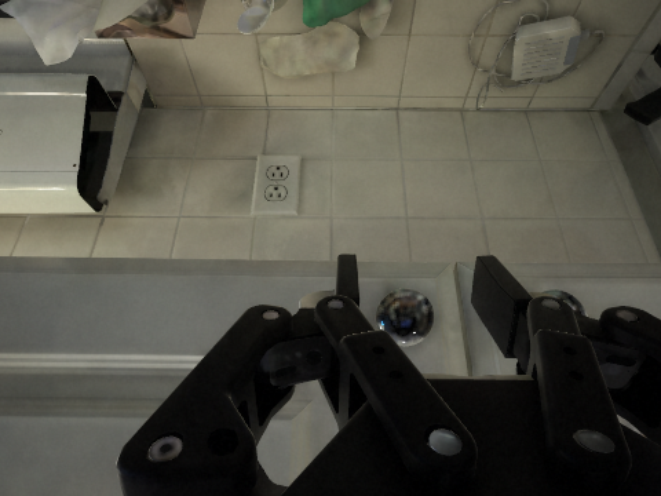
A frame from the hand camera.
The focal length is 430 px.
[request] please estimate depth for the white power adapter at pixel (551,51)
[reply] ~60.0 cm
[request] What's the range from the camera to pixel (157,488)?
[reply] ~7.2 cm
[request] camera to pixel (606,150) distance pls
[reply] ~69.1 cm
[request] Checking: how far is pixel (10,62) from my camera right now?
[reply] ~65.4 cm
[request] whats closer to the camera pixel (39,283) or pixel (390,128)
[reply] Pixel (39,283)
